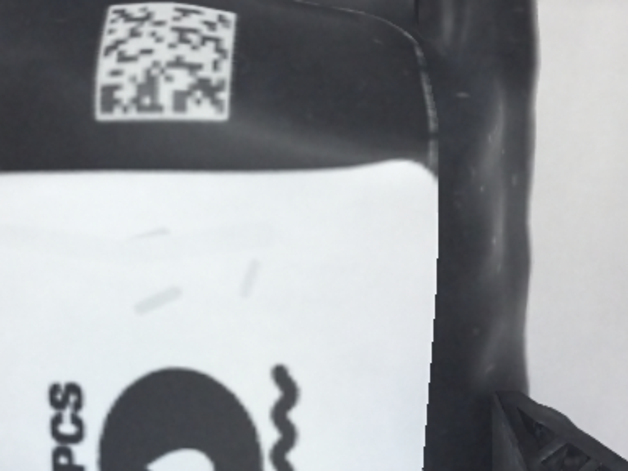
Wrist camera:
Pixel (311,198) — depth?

Roughly 7.9 centimetres from the viewpoint.

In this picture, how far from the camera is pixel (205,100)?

7.9 centimetres, roughly.

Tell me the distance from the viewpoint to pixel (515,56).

Its depth is about 9.6 centimetres.

